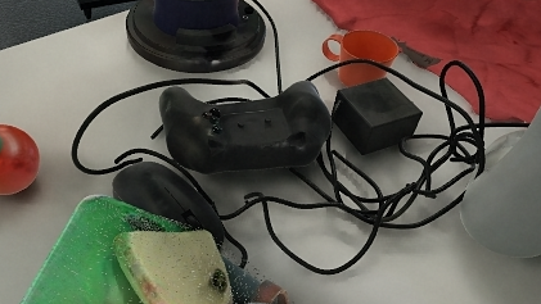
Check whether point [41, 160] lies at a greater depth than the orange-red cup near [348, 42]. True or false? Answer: false
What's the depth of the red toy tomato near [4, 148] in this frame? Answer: approximately 0.361 m
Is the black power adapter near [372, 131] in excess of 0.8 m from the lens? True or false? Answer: false
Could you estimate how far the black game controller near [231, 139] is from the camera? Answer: approximately 0.392 m
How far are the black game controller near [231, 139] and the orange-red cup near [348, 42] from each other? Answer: approximately 0.209 m
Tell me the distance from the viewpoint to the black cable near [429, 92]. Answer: approximately 0.415 m
